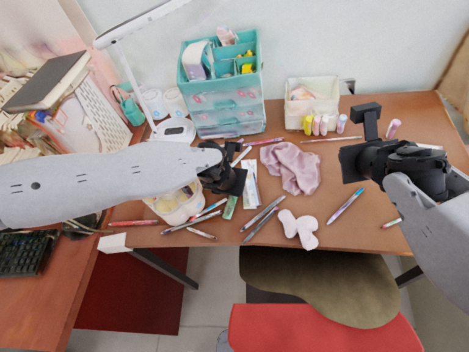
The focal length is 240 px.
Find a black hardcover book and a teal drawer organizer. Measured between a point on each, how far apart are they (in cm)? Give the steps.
Black hardcover book: pixel (40, 90), depth ≈ 56.7 cm
Teal drawer organizer: pixel (225, 108), depth ≈ 72.0 cm
Difference across the image ≈ 43.2 cm
Depth difference = 72.0 − 56.7 = 15.3 cm
Straight-line distance = √(difference across the image² + depth difference²) = √(43.2² + 15.3²) = 45.8 cm
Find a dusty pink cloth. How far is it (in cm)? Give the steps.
Position in the image: (299, 173)
Opposite edges: (260, 154), (320, 181)
Apparent size = √((320 − 260)² + (181 − 154)²) = 66 px
Physical size ≈ 19.3 cm
Distance from the camera = focal length × physical size ÷ apparent size = 240 × 19.3 ÷ 66 = 70.2 cm
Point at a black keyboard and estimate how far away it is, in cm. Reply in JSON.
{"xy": [36, 255], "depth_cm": 64.8}
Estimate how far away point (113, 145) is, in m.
0.81
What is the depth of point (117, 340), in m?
1.21
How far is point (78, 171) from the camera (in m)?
0.35
